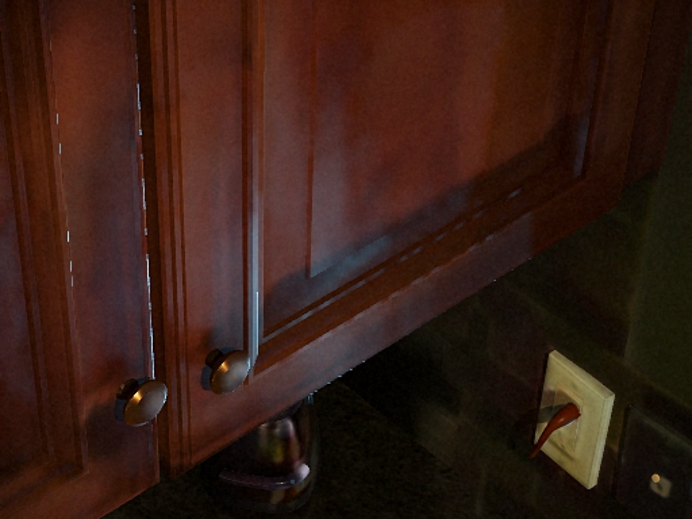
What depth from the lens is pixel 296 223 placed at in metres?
1.02

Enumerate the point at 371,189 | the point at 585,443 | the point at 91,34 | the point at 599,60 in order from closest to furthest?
the point at 91,34 → the point at 371,189 → the point at 599,60 → the point at 585,443

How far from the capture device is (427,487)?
5.727ft

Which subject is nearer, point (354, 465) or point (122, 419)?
point (122, 419)

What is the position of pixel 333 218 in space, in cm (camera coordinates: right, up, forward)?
(-0.8, 2.5, 103.3)

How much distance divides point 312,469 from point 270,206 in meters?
0.77

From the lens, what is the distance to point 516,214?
118.1cm

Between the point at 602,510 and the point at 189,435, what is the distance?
66.2 cm

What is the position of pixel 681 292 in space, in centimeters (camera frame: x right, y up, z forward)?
(27.7, -2.7, 139.2)

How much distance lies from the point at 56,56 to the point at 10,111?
1.40 inches

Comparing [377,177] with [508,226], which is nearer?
[377,177]

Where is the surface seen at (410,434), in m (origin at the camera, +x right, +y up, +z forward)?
(0.069, -0.187, 1.800)

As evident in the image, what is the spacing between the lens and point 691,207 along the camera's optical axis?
134.2 centimetres

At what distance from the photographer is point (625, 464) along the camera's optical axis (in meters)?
1.52

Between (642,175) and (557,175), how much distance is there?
14.5 cm

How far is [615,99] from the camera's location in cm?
119.5

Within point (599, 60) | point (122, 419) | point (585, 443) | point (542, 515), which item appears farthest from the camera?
point (542, 515)

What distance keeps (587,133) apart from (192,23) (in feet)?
1.38

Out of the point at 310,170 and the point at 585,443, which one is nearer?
the point at 310,170

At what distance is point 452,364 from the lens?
5.524 ft

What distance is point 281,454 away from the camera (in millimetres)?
1666

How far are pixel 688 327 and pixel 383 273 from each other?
15.50 inches

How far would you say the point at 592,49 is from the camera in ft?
3.76
